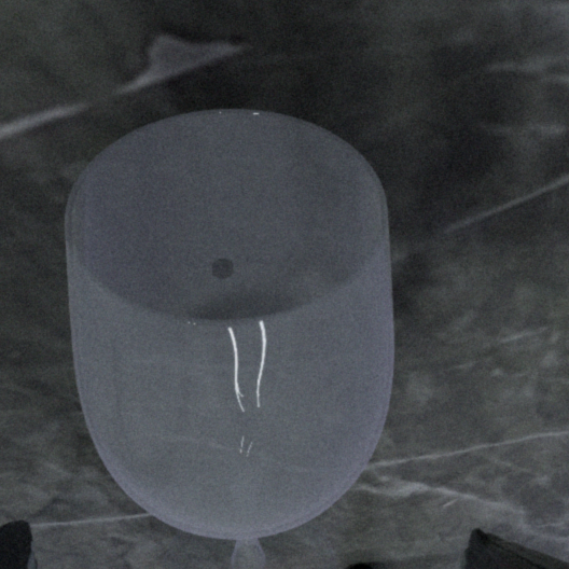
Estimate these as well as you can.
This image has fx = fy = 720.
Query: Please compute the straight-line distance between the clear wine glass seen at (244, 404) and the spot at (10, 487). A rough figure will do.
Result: around 18 cm
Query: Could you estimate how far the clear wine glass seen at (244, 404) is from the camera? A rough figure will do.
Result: around 13 cm
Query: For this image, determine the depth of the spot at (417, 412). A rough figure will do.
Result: around 28 cm
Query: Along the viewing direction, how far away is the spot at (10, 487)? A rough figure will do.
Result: around 27 cm
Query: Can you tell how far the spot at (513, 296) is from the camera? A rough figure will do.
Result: around 24 cm
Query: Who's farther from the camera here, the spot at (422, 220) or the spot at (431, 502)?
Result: the spot at (431, 502)
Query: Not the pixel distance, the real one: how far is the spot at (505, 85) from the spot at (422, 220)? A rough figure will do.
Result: around 4 cm
